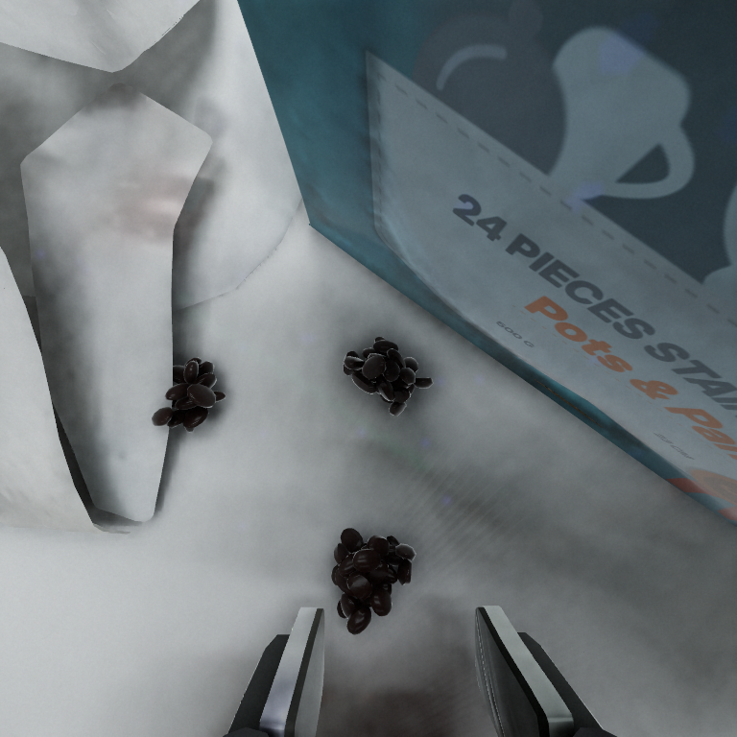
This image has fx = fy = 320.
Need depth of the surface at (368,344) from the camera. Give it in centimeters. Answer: 13 centimeters
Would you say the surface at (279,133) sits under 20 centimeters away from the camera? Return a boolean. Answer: True
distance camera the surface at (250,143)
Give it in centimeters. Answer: 13 centimeters
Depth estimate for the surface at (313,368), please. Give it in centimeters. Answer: 13 centimeters
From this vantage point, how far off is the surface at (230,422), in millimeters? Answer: 126 millimeters
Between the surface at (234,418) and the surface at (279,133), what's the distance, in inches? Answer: 5 inches
